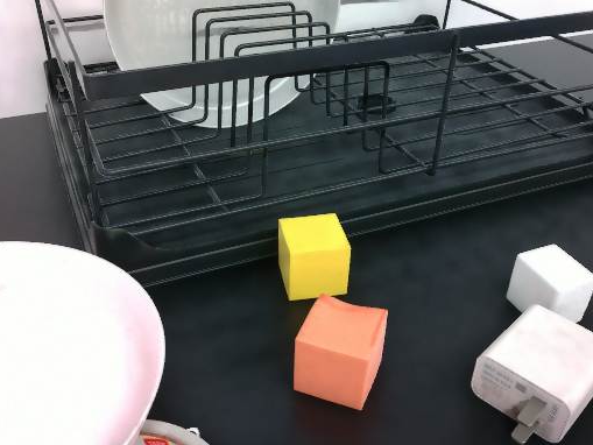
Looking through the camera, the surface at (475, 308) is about 36.0 centimeters away.
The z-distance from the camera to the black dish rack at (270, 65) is 32.6 centimeters.
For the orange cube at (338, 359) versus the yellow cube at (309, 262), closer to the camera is the orange cube.
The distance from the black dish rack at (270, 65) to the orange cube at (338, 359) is 15.1 centimeters.
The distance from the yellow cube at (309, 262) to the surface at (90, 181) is 13.1 centimeters.
